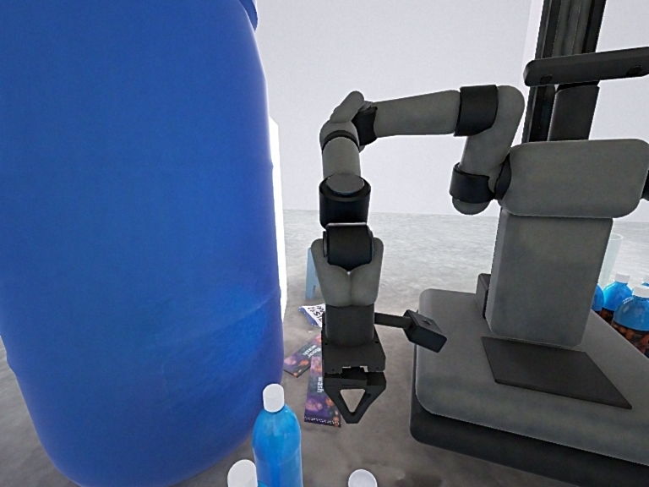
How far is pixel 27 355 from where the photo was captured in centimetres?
42.0

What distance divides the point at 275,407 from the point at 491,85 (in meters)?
0.65

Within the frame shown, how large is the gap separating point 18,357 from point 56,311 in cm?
13.4

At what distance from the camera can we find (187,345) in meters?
0.46

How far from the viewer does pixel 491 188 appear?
1.862 feet

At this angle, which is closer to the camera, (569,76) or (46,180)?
(46,180)

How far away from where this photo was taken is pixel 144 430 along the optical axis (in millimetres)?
459

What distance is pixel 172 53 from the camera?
367mm

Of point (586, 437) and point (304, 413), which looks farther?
point (304, 413)

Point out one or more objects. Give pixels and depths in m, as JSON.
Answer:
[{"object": "floral rectangle", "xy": [313, 349], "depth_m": 0.934}]

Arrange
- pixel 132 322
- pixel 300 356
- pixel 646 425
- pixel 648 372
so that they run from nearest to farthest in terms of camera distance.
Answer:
pixel 132 322 → pixel 646 425 → pixel 648 372 → pixel 300 356

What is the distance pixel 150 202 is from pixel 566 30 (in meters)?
0.82

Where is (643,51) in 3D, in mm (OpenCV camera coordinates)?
(511, -307, 450)

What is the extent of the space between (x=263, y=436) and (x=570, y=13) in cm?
92.7

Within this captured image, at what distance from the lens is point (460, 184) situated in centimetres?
59.0

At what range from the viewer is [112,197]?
1.201 ft

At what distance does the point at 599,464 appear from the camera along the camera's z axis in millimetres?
466

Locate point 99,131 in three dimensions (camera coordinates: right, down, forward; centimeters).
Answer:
(-27.6, -13.7, 34.5)
